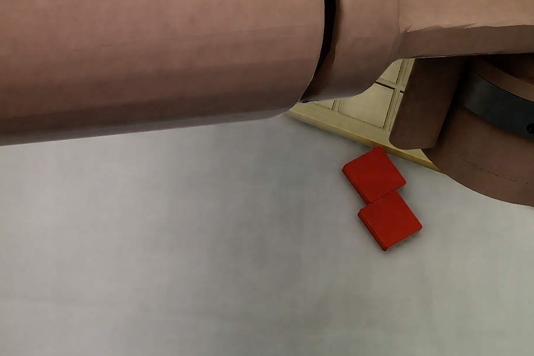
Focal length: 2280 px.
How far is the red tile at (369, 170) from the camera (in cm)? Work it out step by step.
Actual size: about 2.5 cm
Opposite edges: (359, 156), (386, 193)
Size in the image = sqrt((386 - 359)^2 + (193 - 156)^2) = 46 px
Distance from the camera = focal length * actual size / size in the image = 2280 * 2.5 / 46 = 123.9 cm
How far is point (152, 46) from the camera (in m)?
0.631
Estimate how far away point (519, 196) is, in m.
0.763
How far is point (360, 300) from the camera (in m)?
1.179
